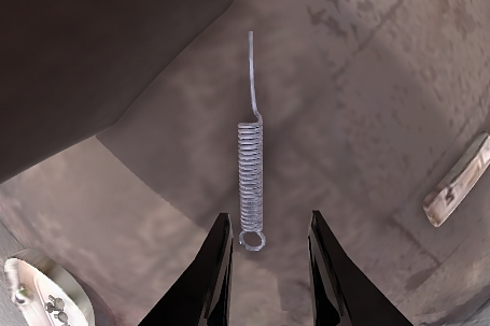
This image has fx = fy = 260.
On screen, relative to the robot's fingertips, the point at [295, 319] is lower.
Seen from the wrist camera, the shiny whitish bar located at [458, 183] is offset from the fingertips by 5.5 in right.
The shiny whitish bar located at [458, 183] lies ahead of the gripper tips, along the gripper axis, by 1.1 in.
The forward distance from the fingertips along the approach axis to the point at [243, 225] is 0.5 in.
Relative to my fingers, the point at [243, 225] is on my left.
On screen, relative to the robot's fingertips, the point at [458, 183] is higher.
